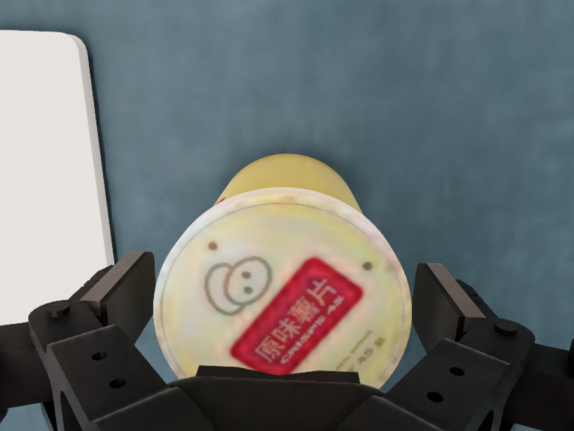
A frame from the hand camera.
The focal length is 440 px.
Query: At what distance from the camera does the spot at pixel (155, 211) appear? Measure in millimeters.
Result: 205 millimeters.
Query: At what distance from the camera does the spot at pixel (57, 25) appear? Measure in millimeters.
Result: 183 millimeters.
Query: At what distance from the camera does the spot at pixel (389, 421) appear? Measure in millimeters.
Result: 60 millimeters.
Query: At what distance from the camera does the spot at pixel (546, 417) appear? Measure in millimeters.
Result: 95 millimeters.
